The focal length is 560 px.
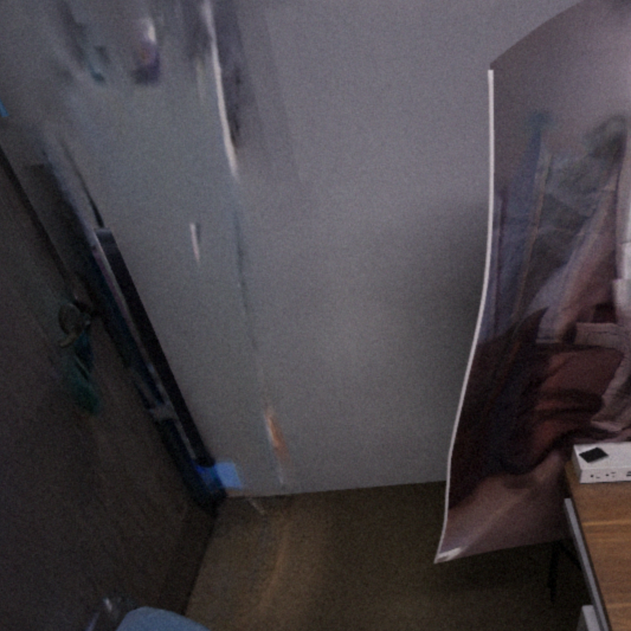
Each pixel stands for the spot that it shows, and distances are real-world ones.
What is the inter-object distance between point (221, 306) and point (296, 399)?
423 millimetres

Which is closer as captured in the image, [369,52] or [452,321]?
[369,52]

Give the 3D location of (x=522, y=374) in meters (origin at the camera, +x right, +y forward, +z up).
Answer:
(0.391, 1.006, -0.111)

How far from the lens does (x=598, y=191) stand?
2.714ft

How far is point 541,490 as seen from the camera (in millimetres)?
1145

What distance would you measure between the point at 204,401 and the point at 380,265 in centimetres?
81.6

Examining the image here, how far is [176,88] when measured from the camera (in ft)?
5.00

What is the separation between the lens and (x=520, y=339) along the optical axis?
969 millimetres

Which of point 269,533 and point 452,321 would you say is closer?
point 452,321

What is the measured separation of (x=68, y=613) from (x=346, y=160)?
4.623 ft

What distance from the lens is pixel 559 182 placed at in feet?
2.68

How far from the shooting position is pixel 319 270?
1.74 m

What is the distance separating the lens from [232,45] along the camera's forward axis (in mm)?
1456

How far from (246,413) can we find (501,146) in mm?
1511

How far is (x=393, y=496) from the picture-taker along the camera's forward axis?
85.62 inches

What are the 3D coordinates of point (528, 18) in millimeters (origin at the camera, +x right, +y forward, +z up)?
(497, 1329, 671)

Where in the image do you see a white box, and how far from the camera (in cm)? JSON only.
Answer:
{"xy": [597, 465], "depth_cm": 101.5}

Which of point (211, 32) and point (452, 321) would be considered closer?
point (211, 32)
